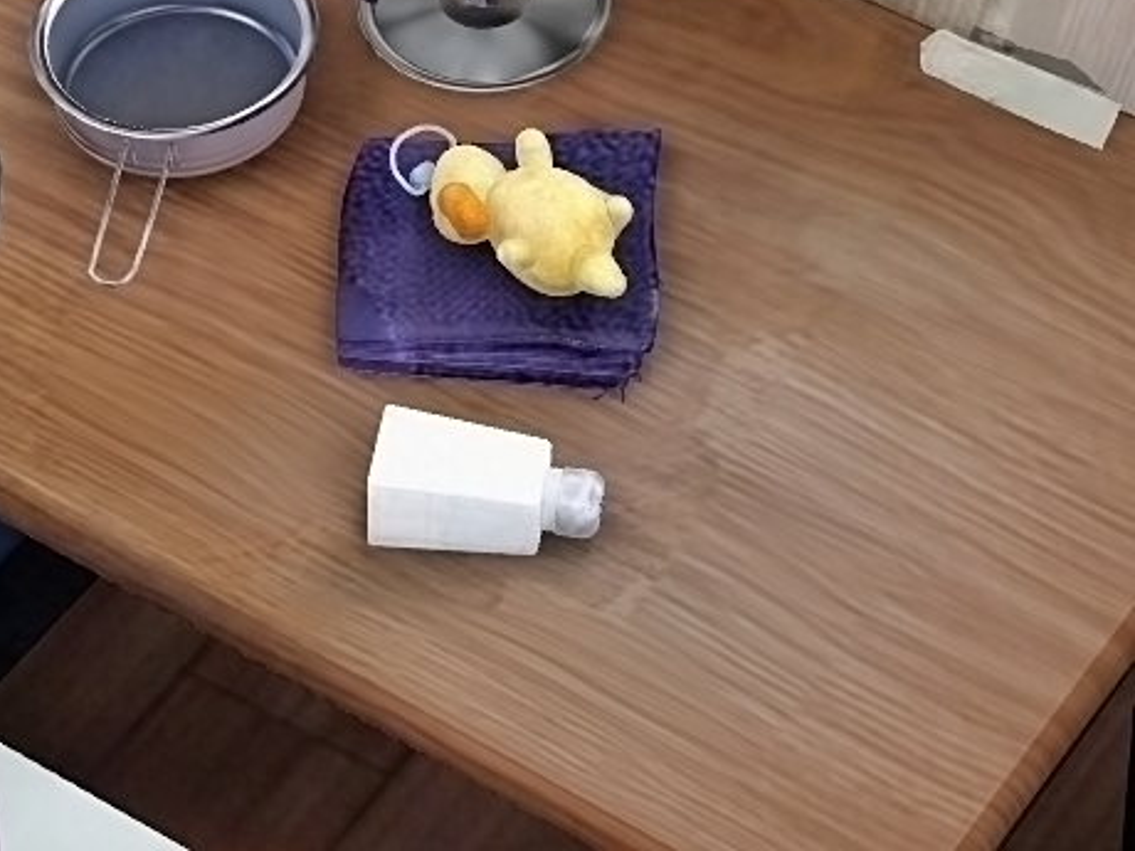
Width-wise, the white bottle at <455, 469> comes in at 0.04 m.
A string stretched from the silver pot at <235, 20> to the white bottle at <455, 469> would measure 0.25 m.
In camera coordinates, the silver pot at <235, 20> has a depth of 1.90 m.
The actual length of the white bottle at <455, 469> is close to 0.08 m.
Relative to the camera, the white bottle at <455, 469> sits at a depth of 1.71 m.
